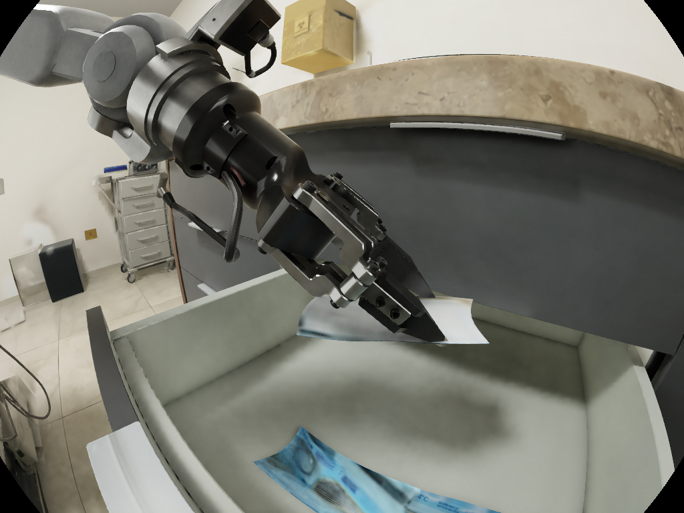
Q: Which sits closer to the camera, the spot at pixel [322, 49] or the spot at pixel [455, 501], in this frame?
A: the spot at pixel [455, 501]
Q: Quick check: how far is the spot at pixel [455, 501] from the spot at pixel [247, 131]?
A: 308 millimetres
Q: Depth to the spot at pixel [506, 322], please.
A: 403 millimetres
Q: From the camera, how far is the spot at pixel [373, 451]?
A: 209 millimetres
